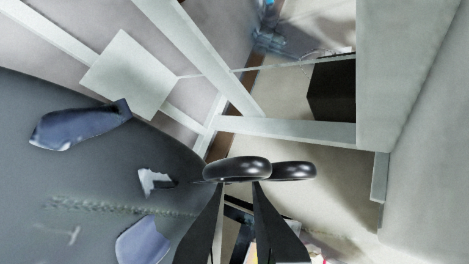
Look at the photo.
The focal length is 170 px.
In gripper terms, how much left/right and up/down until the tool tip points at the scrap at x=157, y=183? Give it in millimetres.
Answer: 107 mm left, 45 mm down
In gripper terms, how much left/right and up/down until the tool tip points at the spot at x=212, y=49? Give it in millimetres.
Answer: 65 mm left, 131 mm up
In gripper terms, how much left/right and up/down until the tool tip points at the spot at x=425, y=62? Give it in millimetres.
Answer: 208 mm right, 104 mm up
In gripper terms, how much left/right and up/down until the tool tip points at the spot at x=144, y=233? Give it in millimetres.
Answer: 122 mm left, 102 mm down
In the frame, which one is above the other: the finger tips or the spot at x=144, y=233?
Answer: the finger tips
